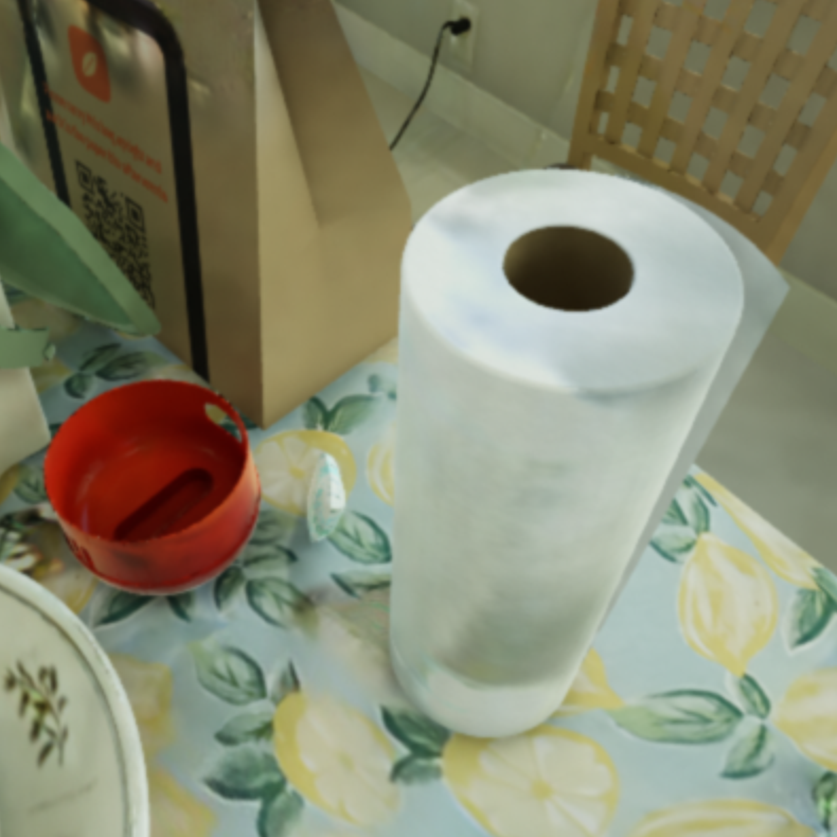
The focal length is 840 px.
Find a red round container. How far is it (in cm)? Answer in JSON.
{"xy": [123, 522], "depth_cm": 52.4}
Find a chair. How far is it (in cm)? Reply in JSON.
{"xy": [806, 168], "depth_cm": 97.8}
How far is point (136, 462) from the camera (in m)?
0.55
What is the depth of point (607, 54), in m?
1.12
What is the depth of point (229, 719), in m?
0.46
